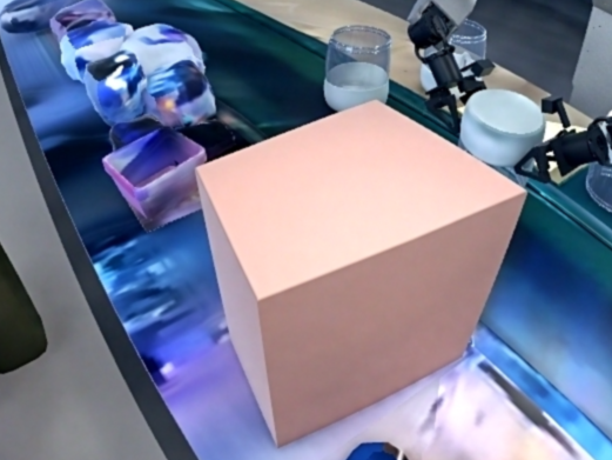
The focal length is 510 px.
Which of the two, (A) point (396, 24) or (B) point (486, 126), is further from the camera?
(A) point (396, 24)

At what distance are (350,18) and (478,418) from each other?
145.0 cm

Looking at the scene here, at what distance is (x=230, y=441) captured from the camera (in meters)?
0.649

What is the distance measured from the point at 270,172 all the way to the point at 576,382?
22.76 inches

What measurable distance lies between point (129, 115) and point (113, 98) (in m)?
0.092

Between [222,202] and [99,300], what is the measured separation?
4.744 feet

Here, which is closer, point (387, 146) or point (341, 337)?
point (341, 337)

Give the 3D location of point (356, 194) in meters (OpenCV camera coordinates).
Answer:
(0.050, -0.035, 0.499)

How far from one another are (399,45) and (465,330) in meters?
1.121

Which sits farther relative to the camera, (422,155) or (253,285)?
(422,155)

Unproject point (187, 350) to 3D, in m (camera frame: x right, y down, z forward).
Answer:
(-0.184, 0.185, 0.756)

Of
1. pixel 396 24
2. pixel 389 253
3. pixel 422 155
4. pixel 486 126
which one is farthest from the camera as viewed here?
pixel 396 24

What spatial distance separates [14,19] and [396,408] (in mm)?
1931

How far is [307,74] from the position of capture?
138.7cm

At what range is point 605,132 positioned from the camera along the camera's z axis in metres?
0.918

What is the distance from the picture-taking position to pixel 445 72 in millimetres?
949

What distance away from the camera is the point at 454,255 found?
1.694 feet

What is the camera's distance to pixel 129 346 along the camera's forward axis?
1.601m

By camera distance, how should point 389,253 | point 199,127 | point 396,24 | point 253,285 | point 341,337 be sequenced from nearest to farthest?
1. point 253,285
2. point 389,253
3. point 341,337
4. point 199,127
5. point 396,24

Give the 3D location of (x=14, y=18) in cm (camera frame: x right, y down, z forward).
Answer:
(-113.7, -84.6, 164.7)

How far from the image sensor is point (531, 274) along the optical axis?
2.816ft

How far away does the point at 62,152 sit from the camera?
45.26 inches

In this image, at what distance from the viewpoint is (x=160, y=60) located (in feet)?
4.215
